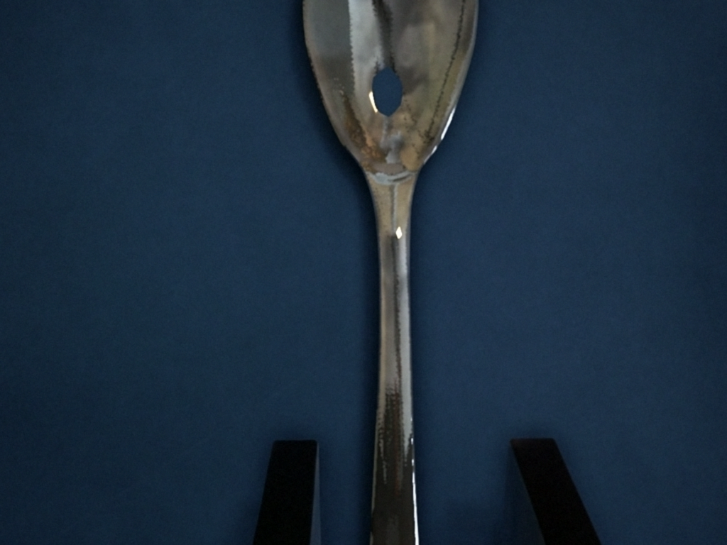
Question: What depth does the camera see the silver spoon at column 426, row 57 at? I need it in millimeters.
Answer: 145 millimeters

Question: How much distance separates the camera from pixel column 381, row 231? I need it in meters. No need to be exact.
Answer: 0.13 meters

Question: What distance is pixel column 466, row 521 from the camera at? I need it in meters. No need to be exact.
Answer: 0.13 meters

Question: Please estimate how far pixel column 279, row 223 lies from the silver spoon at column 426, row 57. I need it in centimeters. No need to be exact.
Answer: 4 centimeters

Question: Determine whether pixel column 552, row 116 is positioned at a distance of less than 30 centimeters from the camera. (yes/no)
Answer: Yes

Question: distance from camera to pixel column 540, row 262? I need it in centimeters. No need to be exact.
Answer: 14 centimeters

